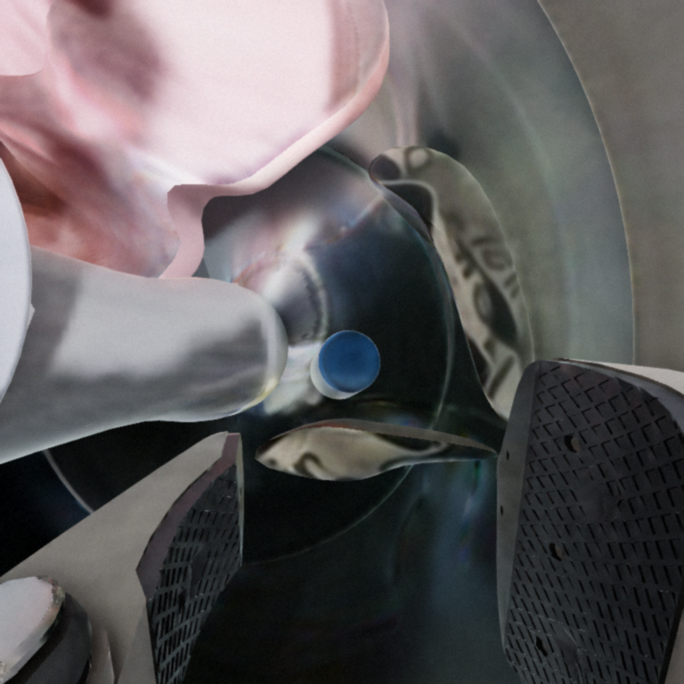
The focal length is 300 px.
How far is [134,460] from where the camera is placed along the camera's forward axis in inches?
10.44

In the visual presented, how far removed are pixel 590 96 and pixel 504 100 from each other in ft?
0.24

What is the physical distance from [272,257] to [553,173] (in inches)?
7.79

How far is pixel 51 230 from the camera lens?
0.16 m

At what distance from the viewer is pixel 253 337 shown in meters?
0.20

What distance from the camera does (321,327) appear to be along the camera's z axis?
0.844 feet

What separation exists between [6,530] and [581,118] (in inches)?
16.16

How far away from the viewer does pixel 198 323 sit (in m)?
0.15

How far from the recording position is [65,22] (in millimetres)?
75

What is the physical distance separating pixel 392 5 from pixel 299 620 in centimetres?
35.9

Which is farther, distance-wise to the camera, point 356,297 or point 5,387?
point 356,297

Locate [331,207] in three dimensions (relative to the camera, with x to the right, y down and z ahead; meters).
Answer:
(-0.009, -0.121, 0.270)

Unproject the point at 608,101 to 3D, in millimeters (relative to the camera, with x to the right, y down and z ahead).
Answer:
(70, -63, 79)

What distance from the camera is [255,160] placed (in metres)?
0.11

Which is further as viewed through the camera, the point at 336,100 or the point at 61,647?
the point at 336,100

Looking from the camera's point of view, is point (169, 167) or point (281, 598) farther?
point (281, 598)

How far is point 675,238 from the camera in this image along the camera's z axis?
0.234 feet
